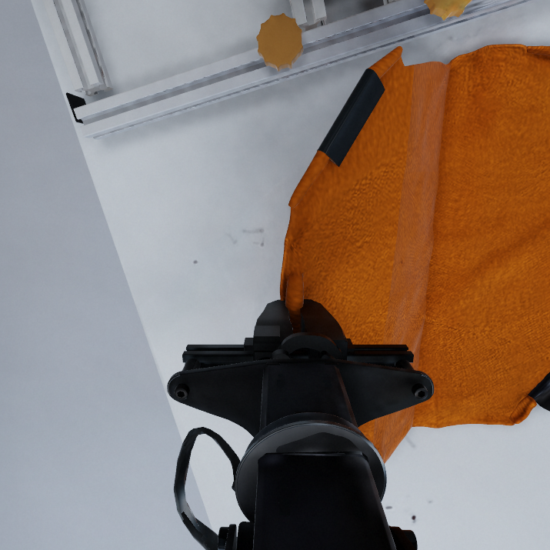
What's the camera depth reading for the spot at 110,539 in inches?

54.8 in

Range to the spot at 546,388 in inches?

11.6 in

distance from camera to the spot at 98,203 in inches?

41.1 in

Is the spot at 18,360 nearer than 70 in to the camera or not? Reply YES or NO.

YES

